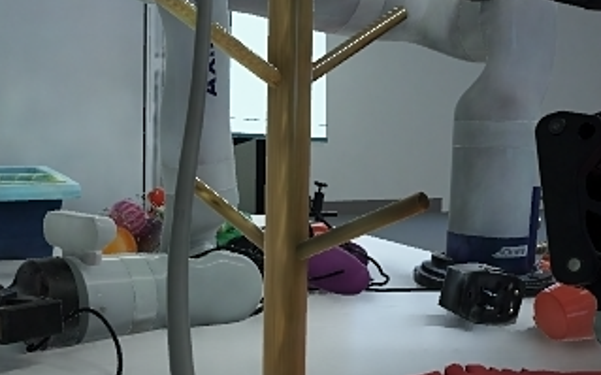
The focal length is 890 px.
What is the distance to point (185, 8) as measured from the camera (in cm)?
40.5

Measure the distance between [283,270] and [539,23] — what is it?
65.7 centimetres

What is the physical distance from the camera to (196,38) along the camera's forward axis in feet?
0.973

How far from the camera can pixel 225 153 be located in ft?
2.729

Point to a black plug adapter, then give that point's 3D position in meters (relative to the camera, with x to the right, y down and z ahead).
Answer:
(468,293), at (0.155, 0.100, 0.867)

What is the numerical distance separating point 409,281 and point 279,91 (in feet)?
2.222

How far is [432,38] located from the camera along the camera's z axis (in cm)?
104.5

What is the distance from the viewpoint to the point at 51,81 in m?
1.628

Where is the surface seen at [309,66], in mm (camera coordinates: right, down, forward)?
(4, -61, 457)

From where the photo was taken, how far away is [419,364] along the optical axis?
0.729 meters

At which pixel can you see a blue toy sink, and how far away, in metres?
(16, 230), 1.153 metres

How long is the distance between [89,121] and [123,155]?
93 mm

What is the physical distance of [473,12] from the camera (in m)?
1.033

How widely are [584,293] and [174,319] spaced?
2.189ft

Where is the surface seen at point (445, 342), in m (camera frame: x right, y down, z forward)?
(0.126, 0.137, 0.807)

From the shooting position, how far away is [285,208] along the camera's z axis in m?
0.456
